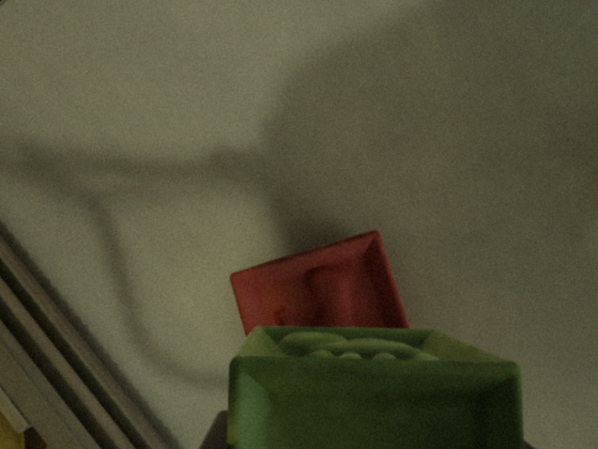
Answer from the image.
Which object, the spot at (x=209, y=18) or the spot at (x=323, y=267), has more distance to the camera?
=> the spot at (x=209, y=18)
please estimate depth for the spot at (x=213, y=182)
=> roughly 23.7 centimeters
I'd like to know the distance between the spot at (x=213, y=182) and the spot at (x=323, y=267).
=> roughly 8.3 centimeters
